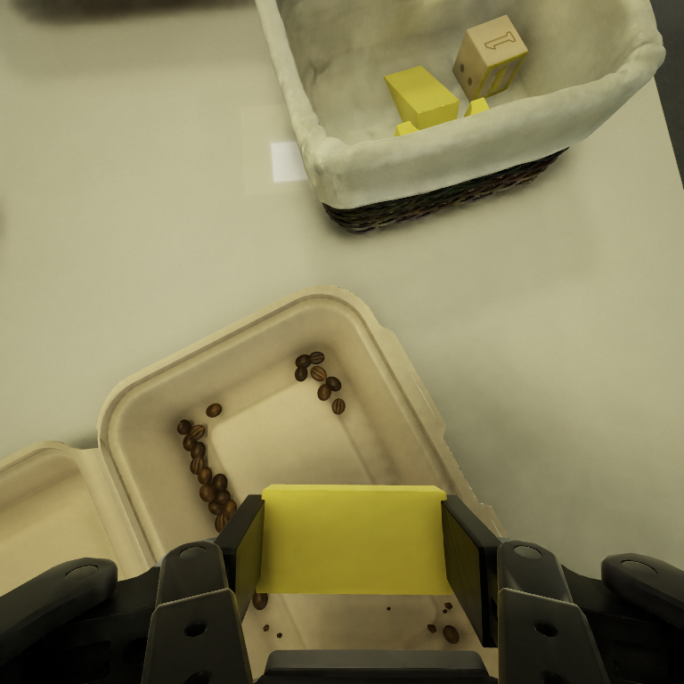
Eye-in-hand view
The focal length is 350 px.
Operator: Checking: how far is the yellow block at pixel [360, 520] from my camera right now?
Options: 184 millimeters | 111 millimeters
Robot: 111 millimeters
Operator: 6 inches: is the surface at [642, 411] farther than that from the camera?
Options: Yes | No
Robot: Yes
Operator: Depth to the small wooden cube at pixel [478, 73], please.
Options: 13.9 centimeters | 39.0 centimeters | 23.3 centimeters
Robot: 23.3 centimeters
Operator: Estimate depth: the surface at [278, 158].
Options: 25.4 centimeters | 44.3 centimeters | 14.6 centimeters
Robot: 25.4 centimeters
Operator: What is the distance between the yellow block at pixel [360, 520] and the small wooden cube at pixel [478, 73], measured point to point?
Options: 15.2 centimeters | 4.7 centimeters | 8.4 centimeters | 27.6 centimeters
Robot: 27.6 centimeters
